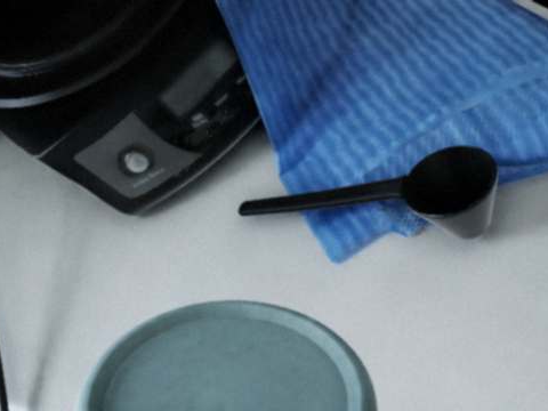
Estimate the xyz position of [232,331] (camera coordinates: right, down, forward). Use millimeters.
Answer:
(-9, 26, 143)

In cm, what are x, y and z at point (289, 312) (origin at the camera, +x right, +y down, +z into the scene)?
(0.3, 2.3, 14.6)

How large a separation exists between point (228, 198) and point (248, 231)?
0.067 feet

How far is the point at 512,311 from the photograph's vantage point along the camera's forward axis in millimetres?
262

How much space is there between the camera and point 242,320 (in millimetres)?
147

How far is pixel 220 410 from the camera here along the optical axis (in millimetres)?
125

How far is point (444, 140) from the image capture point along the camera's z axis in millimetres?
296

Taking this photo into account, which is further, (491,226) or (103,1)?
(103,1)

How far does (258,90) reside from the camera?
0.310 metres

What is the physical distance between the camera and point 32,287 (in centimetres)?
33.3

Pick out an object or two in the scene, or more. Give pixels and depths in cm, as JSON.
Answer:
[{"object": "black coffee scoop", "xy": [469, 185], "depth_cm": 27.2}]

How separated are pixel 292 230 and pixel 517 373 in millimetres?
107

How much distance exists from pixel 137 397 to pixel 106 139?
7.57 inches

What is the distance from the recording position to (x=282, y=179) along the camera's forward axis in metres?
0.313

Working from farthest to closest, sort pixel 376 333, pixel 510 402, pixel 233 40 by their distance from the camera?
pixel 233 40 > pixel 376 333 > pixel 510 402

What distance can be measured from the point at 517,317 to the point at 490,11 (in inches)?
5.54

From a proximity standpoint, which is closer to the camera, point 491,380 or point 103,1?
point 491,380

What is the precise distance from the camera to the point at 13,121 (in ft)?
1.039
